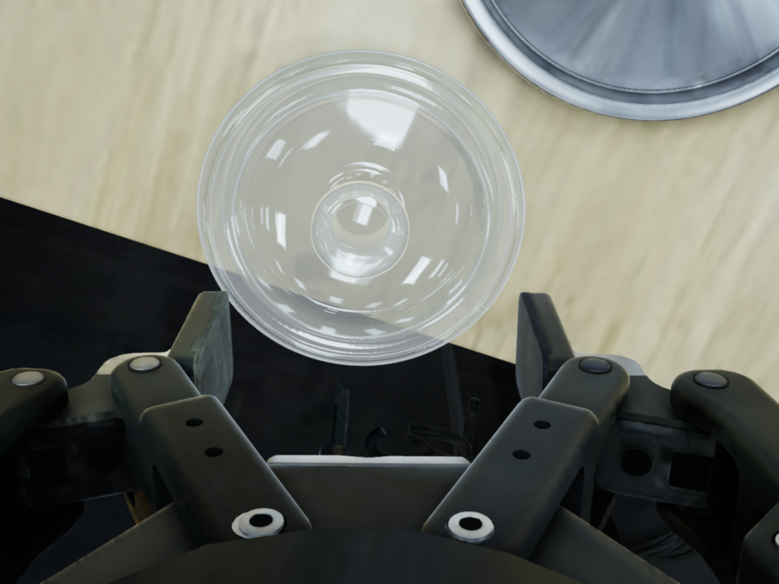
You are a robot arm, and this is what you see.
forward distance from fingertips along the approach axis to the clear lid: 1.2 in
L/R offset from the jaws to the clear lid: 0.2 in left
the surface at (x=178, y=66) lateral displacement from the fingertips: 2.1 in left
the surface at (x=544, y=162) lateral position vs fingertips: 1.9 in right
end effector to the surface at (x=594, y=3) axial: 2.0 in
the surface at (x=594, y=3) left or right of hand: right
